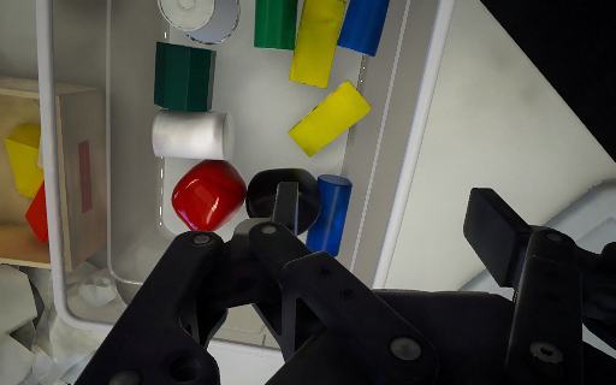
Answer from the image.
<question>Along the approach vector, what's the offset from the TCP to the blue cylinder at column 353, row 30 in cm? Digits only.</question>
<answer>14.6</answer>
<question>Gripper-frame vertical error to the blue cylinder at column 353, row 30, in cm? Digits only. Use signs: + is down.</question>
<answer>-5.6</answer>
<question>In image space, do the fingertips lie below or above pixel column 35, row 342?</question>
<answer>above</answer>
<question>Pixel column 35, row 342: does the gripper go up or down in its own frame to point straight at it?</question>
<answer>down</answer>
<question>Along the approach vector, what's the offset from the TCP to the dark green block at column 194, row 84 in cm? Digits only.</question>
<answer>13.8</answer>
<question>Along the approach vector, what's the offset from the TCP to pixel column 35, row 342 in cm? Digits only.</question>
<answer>14.3</answer>
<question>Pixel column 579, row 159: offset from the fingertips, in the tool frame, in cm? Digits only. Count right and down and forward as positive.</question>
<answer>[18.7, 4.1, 15.7]</answer>
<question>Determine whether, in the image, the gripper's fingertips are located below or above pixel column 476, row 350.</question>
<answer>above</answer>
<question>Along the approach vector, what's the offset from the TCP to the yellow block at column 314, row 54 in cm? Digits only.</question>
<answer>15.6</answer>
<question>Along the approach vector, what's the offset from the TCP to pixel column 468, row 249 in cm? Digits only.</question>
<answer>15.0</answer>
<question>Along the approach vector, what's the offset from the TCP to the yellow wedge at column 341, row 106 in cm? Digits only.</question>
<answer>14.5</answer>
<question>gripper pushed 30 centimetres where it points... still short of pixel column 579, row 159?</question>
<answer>no</answer>
